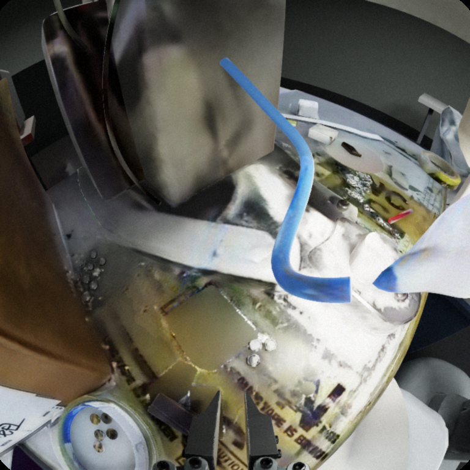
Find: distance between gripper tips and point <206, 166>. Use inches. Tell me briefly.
The separation between the fingertips and point <206, 166> measures 7.7 inches.

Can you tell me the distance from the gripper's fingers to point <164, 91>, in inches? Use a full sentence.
The gap from the gripper tips to point <164, 91> is around 8.5 inches.

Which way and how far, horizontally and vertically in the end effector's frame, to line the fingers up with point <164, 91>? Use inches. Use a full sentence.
Move the gripper 2.0 inches to the left and 8.2 inches up.

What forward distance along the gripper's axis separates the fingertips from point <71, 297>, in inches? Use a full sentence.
Point <71, 297> lies ahead of the gripper tips, along the gripper axis, by 1.4 inches.

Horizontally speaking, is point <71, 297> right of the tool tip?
no

